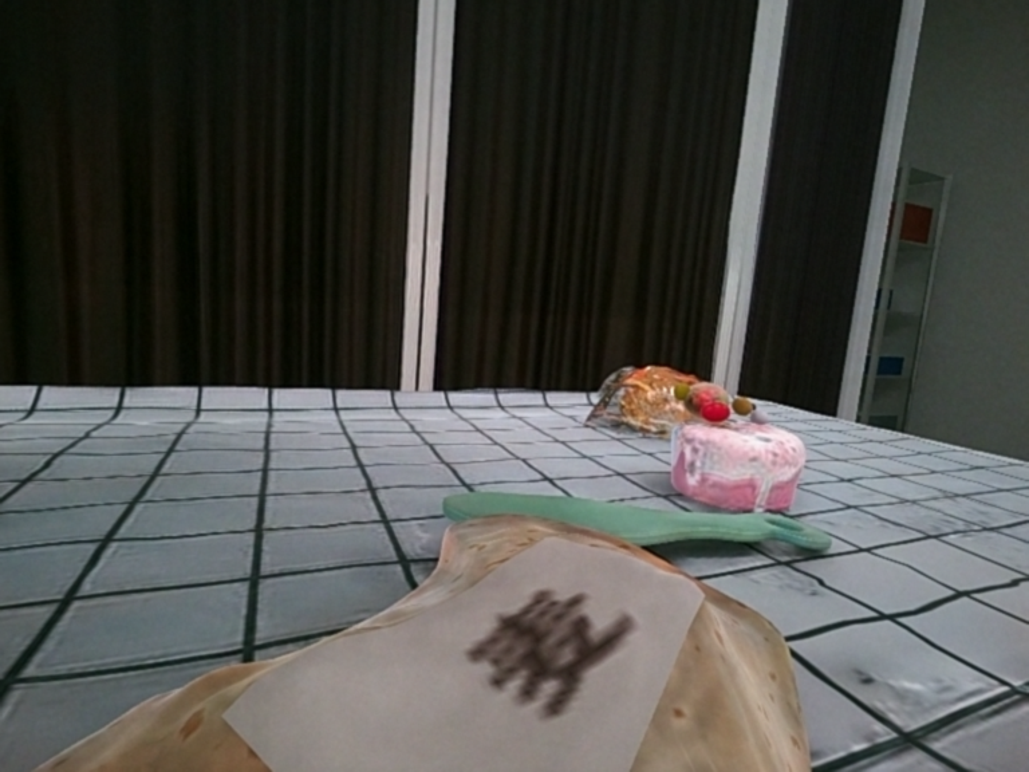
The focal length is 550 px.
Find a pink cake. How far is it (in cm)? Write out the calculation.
Location: (701, 465)
Endpoints: (719, 506), (746, 398)
Span in pixels = √((746 − 719)² + (506 − 398)²) = 111 px
Physical span ≈ 5.9 cm
Distance = focal length × physical span ÷ span in pixels = 550 × 5.9 ÷ 111 = 29.2 cm
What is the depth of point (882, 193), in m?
1.19
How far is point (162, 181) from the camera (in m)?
0.63
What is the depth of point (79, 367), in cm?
62.7
